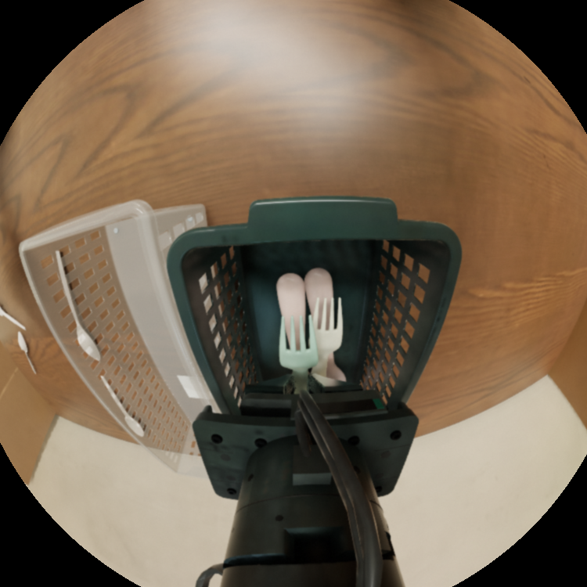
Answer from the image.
* **the mint green fork at x=302, y=358 distance from viewpoint:** 14.2 centimetres
* **closer one (the spot at x=231, y=485, the clear plastic basket at x=125, y=235):** The spot at x=231, y=485
* **distance from camera to the spot at x=172, y=132:** 12.3 centimetres
* **camera-to-off-white fork at x=326, y=337 distance:** 16.7 centimetres
* **camera range to the dark plastic basket at x=308, y=243:** 16.6 centimetres
* **the spot at x=387, y=519 distance to camera:** 23.0 centimetres
